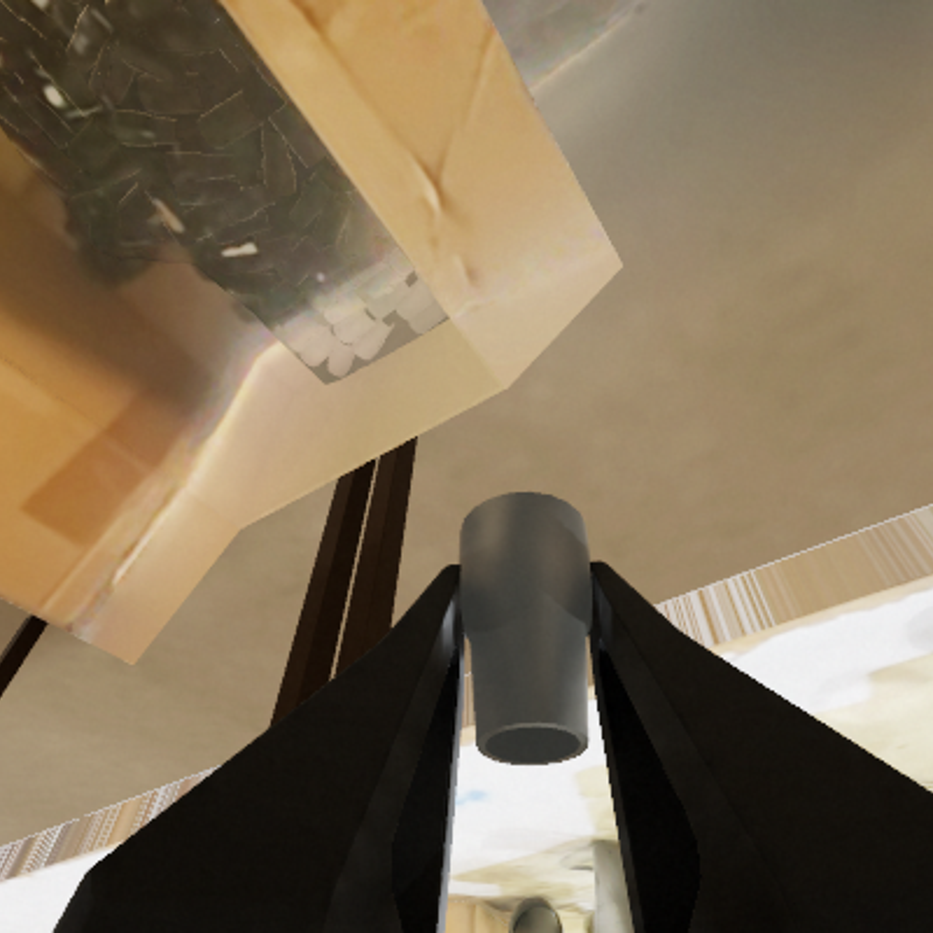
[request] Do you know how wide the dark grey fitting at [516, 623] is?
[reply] I'd put it at 2.2 cm.
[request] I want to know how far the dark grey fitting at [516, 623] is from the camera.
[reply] The camera is 9.7 cm from the dark grey fitting at [516, 623].
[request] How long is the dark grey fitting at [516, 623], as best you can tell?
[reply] Around 4.7 cm long.
